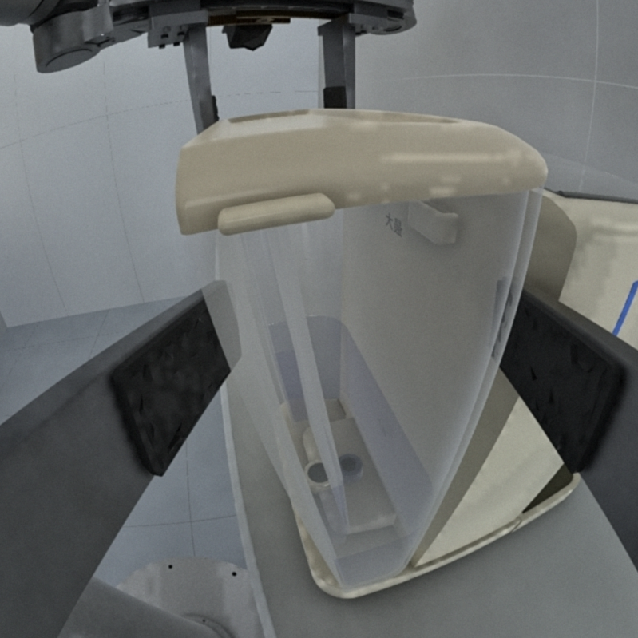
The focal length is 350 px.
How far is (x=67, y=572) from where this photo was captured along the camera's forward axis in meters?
0.029

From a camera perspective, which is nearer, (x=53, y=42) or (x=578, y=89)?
(x=53, y=42)

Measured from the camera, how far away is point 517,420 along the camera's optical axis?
4.10 inches

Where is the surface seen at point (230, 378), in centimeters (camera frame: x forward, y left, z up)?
(42.3, 11.2, -7.6)

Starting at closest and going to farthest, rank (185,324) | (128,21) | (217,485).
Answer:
(185,324) < (128,21) < (217,485)

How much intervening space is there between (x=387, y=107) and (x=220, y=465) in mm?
1420

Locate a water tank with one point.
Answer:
[301,263]

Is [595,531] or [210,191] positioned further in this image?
[595,531]

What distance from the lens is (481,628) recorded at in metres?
0.171

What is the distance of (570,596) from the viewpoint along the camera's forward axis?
0.557 feet

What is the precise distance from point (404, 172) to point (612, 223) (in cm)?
7.9

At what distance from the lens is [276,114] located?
0.169 meters

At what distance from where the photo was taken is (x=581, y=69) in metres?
0.341

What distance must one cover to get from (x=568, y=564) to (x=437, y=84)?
1.004 m

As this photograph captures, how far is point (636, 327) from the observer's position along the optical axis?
104 mm

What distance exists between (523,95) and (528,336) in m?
0.699

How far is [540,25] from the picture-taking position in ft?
1.219

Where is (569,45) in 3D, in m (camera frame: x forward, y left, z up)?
(0.339, -0.419, 0.461)
